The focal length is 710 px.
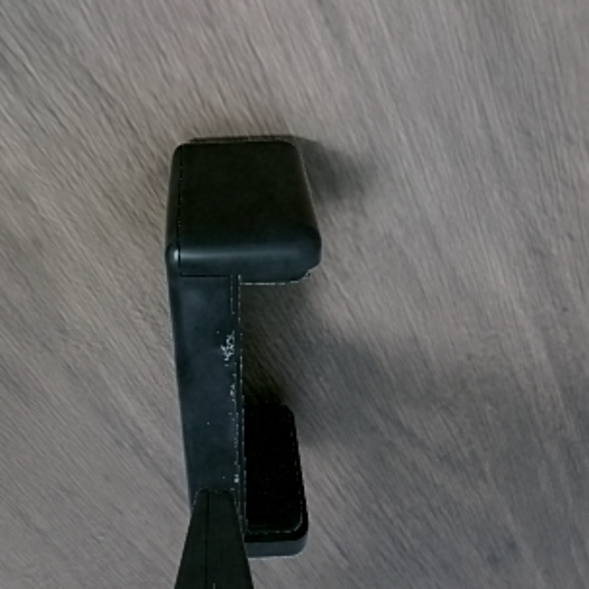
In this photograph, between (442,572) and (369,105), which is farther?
(442,572)

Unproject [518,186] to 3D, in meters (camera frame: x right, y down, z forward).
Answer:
(0.045, -0.023, 0.149)

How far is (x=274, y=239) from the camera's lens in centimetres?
10.8

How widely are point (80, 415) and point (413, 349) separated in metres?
0.083

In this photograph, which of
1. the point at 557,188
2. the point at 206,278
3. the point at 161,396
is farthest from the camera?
the point at 161,396

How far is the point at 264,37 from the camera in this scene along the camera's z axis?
0.401ft

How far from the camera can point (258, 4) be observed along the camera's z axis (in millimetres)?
118

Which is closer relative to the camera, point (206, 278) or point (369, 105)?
point (206, 278)

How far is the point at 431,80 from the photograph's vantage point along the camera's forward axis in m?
0.131

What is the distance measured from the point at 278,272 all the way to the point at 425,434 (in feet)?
0.328

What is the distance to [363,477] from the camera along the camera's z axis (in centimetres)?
20.4

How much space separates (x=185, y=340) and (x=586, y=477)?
14.2 centimetres

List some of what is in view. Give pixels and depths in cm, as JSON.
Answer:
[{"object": "black bracket", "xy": [223, 235], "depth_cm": 10.7}]

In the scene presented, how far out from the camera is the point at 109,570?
0.220 meters

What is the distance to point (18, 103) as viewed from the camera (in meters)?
0.124

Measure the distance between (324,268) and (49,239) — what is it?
2.32 inches

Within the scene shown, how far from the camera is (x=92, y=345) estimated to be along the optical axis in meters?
0.164

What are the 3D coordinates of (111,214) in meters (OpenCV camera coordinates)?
(-0.038, -0.017, 0.142)
